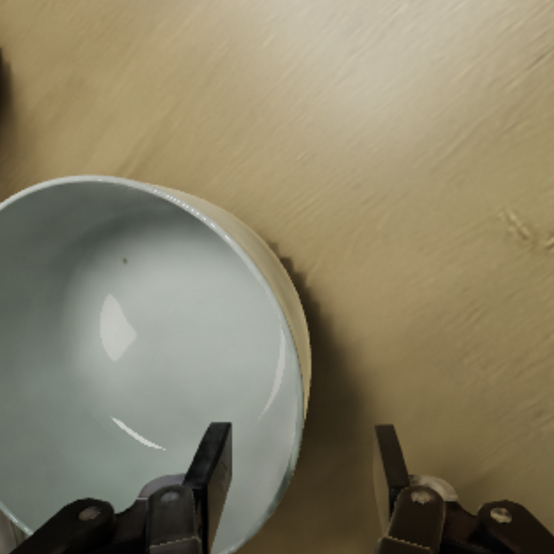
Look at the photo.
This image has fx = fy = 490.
Depth comparison of point 131,449 and point 305,138: the farther is point 131,449.
distance from point 319,379 to point 4,291 is roughly seventeen centimetres
The camera sees point 4,291 at a depth of twenty-six centimetres.
The distance between the lens and point 282,143 is twenty-four centimetres.
In the real scene, point 282,143 and point 85,521 are separated by seventeen centimetres, point to point.
In this image, the depth of point 268,146 is roughly twenty-four centimetres.
Between point 319,379 and point 85,521, the greater distance from the camera belongs to point 319,379.
